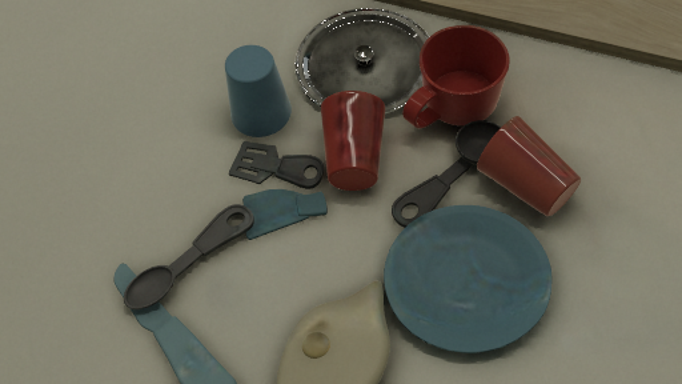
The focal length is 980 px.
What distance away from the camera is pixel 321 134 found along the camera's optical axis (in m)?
0.663

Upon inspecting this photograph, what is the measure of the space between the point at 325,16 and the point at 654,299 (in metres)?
0.310

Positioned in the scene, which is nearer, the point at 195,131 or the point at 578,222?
the point at 578,222

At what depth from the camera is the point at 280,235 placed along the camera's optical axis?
2.040 feet

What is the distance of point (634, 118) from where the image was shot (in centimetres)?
64.9

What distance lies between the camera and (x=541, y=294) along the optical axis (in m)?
0.575

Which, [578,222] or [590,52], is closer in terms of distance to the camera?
[578,222]

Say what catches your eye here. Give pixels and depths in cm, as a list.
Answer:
- grey utensil (468, 144): 64.4 cm
- blue plate (452, 292): 58.7 cm
- red tumbler (532, 174): 59.2 cm
- blue utensil (192, 355): 57.7 cm
- red cup (452, 60): 67.1 cm
- blue cup (260, 84): 62.6 cm

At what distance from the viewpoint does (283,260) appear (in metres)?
0.612

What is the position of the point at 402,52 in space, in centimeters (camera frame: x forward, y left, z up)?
(69.2, -4.4, 9.8)

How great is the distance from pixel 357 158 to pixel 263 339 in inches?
4.95

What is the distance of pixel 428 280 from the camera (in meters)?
0.592

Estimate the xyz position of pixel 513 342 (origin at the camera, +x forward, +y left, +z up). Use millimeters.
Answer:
(560, -99, -86)

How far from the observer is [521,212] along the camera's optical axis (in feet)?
2.022

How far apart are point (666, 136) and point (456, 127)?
0.137 meters

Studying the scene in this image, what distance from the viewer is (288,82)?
2.263ft

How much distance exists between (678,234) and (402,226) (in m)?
0.169

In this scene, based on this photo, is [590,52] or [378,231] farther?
[590,52]
